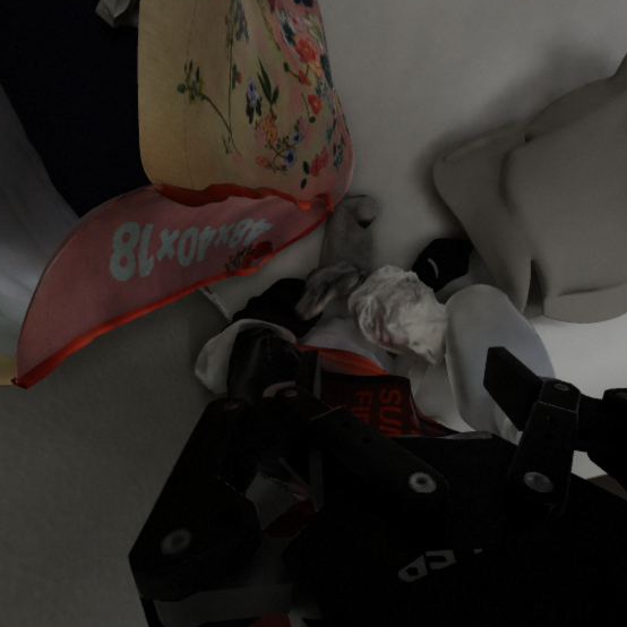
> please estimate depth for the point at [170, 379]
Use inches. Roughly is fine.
It's about 19 inches away.
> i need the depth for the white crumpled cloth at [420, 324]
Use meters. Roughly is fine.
It's about 0.39 meters away.
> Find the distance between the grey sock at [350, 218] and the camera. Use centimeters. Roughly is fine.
Approximately 51 centimeters.
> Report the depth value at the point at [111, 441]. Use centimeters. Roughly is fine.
38 centimeters from the camera.
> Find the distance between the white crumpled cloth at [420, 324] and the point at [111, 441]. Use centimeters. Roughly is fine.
It's about 36 centimeters.
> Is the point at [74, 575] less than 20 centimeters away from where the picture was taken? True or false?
false
